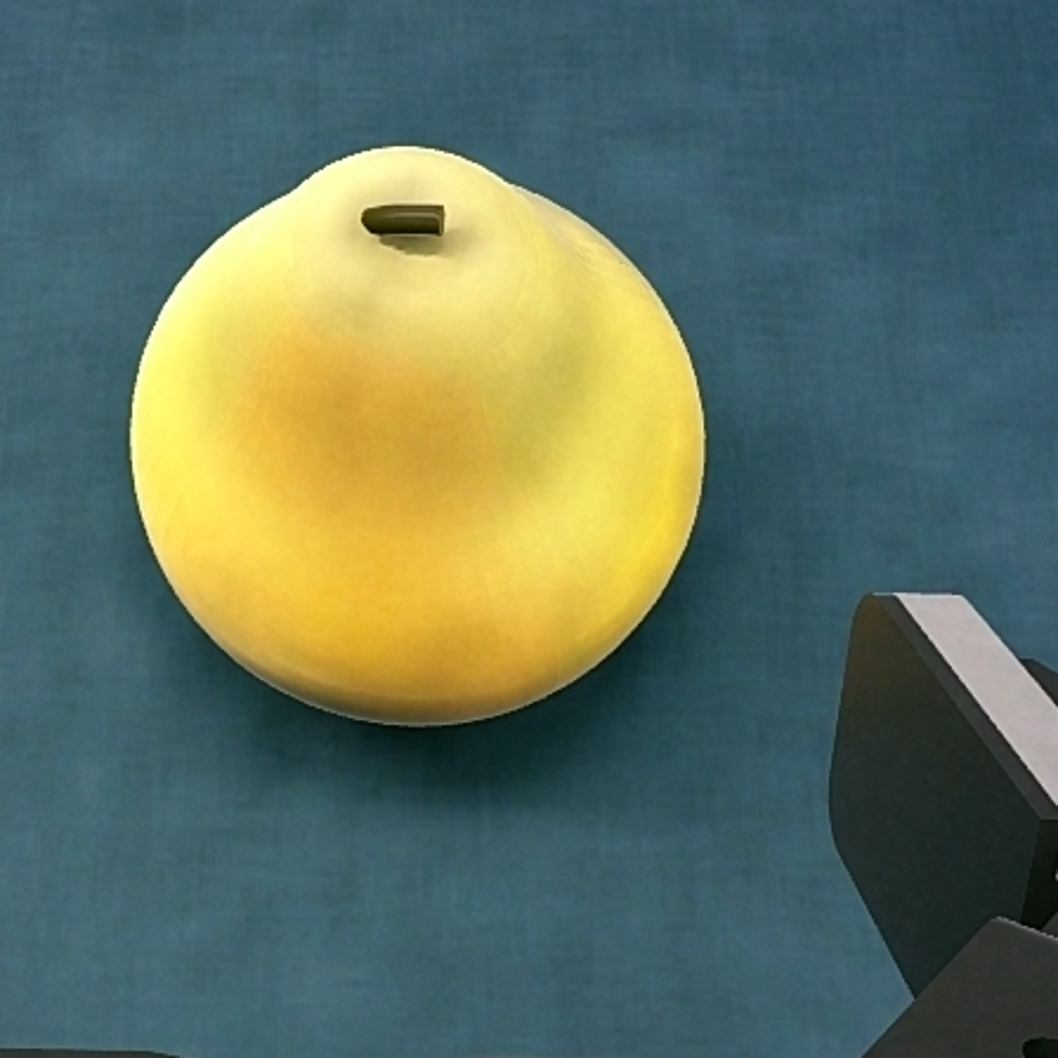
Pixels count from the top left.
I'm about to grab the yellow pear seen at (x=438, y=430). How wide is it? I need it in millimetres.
73 mm
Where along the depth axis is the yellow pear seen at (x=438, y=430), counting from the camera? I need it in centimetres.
21.2 cm
